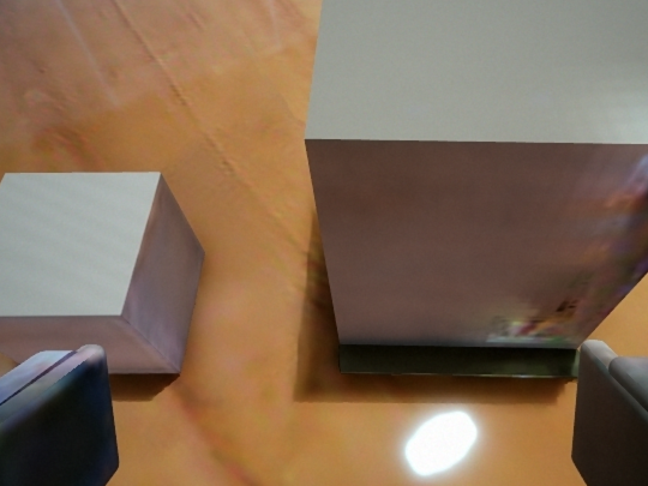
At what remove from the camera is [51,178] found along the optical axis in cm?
20.2

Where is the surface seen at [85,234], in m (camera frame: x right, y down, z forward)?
(-0.082, -0.003, 0.187)

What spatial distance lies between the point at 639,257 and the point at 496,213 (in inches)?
2.00

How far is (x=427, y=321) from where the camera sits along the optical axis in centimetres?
19.0

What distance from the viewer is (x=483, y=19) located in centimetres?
13.0

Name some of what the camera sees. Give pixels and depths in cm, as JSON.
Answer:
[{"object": "small block", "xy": [88, 234], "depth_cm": 18.7}]

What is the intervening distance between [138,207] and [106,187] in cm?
1.7

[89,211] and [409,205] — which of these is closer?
[409,205]

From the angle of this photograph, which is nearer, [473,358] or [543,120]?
[543,120]

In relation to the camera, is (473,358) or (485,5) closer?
(485,5)

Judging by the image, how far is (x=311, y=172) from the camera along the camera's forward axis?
122 millimetres

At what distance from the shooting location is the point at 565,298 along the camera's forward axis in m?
0.167

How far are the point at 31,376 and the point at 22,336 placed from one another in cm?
12.6

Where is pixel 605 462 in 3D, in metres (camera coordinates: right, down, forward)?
(0.041, 0.032, 0.071)

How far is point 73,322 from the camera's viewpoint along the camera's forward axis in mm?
175

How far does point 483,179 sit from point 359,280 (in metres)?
0.061

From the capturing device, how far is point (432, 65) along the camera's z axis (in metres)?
0.122

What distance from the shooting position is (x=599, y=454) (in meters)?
0.073
